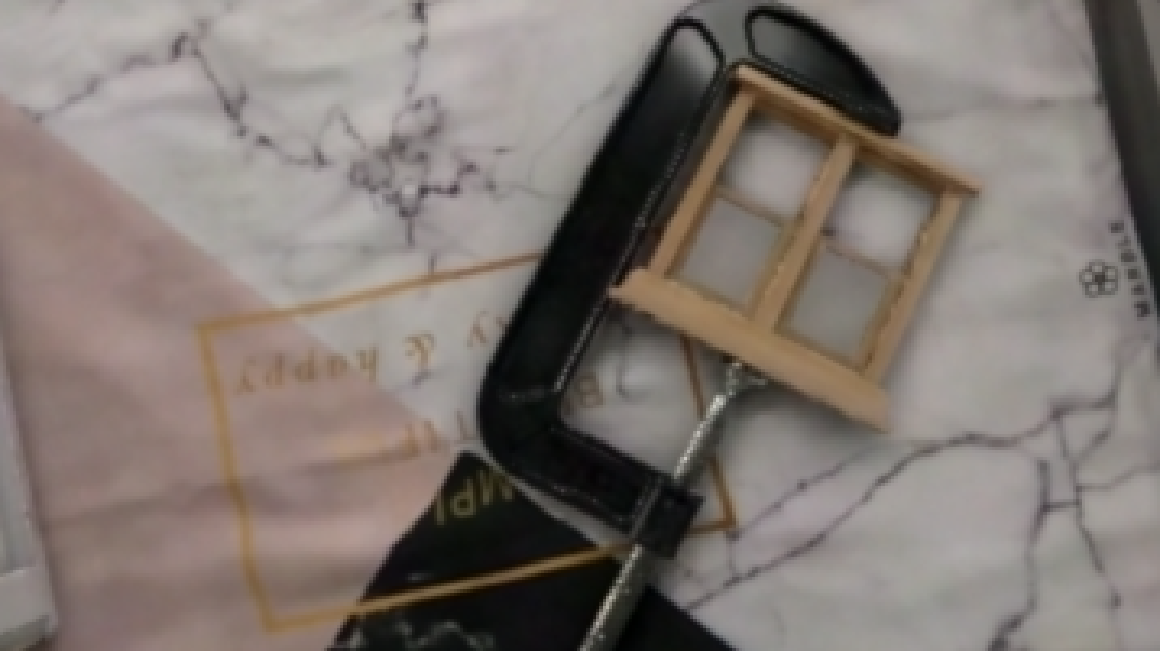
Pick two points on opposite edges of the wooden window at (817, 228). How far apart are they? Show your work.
Real size ≈ 14.5 cm
Opposite edges: (748, 366), (869, 126)
Apparent size = √((869 − 748)² + (366 − 126)²) = 269 px
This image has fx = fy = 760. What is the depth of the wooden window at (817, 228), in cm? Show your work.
Depth = focal length × real size / apparent size = 760 × 14.5 / 269 = 41.0 cm
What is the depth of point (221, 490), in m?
0.411
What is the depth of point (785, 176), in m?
0.426
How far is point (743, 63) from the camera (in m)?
0.412
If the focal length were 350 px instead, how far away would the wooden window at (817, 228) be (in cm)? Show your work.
Depth = focal length × real size / apparent size = 350 × 14.5 / 269 = 18.9 cm
